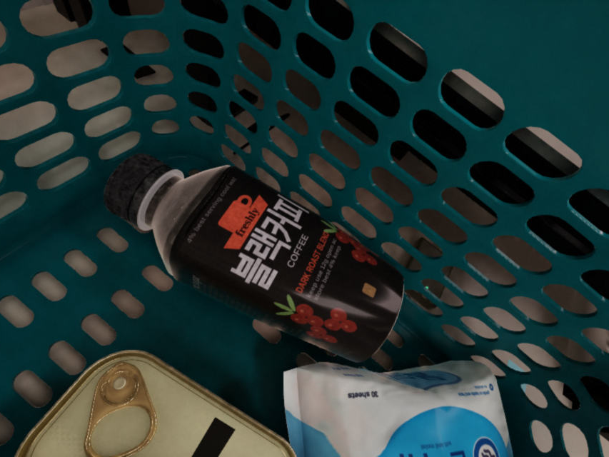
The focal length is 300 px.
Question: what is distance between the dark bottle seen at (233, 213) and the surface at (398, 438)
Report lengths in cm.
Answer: 12.9 cm

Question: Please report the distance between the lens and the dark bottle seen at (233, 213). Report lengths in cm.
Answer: 15.1 cm

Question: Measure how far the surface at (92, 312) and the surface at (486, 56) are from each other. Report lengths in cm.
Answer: 22.4 cm

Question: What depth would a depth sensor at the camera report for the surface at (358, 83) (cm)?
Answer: 14.9 cm

